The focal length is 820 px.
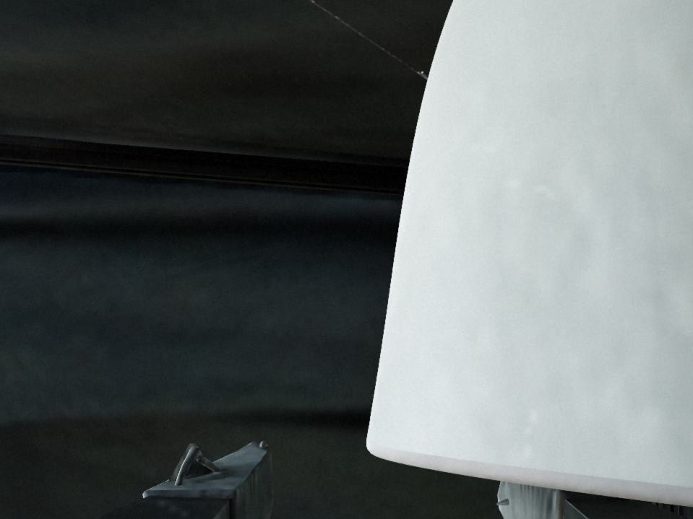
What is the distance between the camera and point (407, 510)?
72.3 cm

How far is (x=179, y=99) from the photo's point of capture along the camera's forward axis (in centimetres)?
66.4

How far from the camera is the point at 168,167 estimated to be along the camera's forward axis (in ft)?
2.279

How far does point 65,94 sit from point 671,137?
2.090 feet

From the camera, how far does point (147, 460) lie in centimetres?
70.9

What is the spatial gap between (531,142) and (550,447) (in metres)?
0.038

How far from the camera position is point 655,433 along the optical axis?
0.278 feet

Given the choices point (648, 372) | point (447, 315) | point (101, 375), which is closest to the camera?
point (648, 372)

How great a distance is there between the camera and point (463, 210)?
11.2cm

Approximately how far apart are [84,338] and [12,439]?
0.357 ft

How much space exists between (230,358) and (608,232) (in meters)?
0.620

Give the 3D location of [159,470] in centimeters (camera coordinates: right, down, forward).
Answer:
(-16.3, 18.4, 71.3)

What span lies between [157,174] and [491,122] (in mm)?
625

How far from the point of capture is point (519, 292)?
3.93 inches

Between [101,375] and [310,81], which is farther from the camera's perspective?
[101,375]

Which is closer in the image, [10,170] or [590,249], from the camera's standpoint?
[590,249]

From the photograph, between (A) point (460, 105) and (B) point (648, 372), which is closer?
(B) point (648, 372)

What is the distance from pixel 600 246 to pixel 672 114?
0.055 ft

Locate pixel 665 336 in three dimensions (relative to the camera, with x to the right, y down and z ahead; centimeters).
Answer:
(3.3, 0.8, 8.7)

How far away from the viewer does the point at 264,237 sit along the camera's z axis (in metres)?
0.730

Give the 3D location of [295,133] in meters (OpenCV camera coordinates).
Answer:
(-0.043, -0.105, 0.688)

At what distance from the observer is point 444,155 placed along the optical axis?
0.396 ft

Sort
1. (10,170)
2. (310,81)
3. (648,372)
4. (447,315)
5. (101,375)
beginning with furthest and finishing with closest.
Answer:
(10,170), (101,375), (310,81), (447,315), (648,372)
